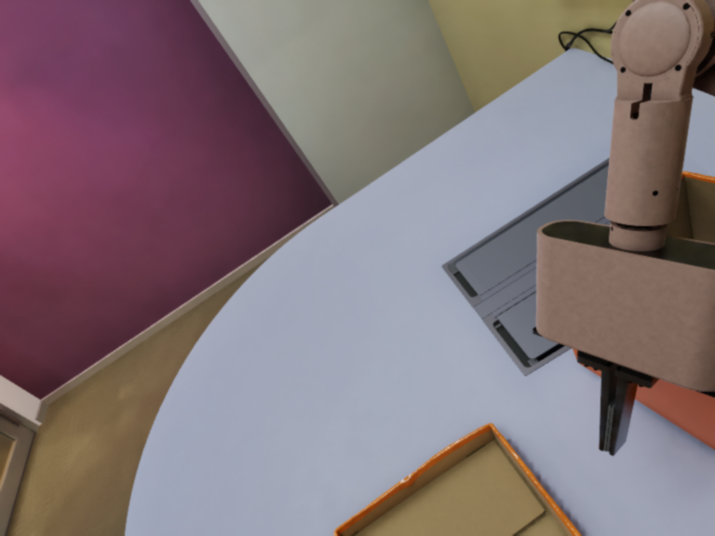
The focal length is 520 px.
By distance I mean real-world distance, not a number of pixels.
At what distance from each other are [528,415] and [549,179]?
20.11 inches

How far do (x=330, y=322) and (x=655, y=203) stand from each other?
0.769 metres

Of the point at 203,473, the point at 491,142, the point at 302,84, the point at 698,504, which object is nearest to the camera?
the point at 698,504

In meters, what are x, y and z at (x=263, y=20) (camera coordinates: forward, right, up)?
(1.914, -0.347, 0.911)

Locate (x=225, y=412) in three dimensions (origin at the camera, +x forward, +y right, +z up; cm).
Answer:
(103.8, -26.2, -28.8)

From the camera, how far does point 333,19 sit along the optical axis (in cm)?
198.3

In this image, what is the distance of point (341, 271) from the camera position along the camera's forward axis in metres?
1.170

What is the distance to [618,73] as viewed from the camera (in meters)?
0.358

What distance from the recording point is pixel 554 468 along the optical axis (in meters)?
0.650

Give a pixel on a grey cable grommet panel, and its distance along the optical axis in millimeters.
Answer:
[501,292], 887 millimeters

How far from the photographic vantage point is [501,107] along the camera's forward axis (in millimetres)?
1305

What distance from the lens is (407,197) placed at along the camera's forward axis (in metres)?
1.239

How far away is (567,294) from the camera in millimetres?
423

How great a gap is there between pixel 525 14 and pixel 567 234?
1264mm

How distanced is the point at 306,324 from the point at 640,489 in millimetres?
680

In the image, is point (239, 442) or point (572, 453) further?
point (239, 442)

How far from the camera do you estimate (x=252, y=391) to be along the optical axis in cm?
104.1

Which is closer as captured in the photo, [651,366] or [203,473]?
[651,366]
